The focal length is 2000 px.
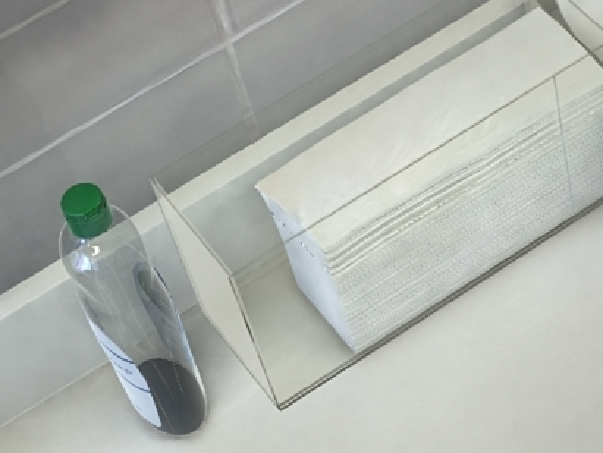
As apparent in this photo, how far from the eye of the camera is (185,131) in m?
1.369

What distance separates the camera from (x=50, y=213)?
134.8 cm

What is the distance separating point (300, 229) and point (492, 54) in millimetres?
188

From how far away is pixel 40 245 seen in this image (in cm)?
136.2

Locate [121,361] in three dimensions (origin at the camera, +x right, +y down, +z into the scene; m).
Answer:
(-0.119, 0.089, 1.327)

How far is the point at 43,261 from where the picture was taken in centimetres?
137.3

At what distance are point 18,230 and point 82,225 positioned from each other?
112mm

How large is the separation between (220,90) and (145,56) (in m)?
0.075

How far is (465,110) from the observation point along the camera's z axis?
1360 millimetres

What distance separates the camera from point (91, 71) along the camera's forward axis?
1288mm

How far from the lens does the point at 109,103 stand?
1314 mm

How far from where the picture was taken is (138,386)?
134.6cm

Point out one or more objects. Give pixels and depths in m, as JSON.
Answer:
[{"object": "clear napkin holder", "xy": [476, 223], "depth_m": 1.381}, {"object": "clear bottle", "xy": [141, 330], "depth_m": 1.293}]

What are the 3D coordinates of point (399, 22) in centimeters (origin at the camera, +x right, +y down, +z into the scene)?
(7.0, -14.5, 141.8)
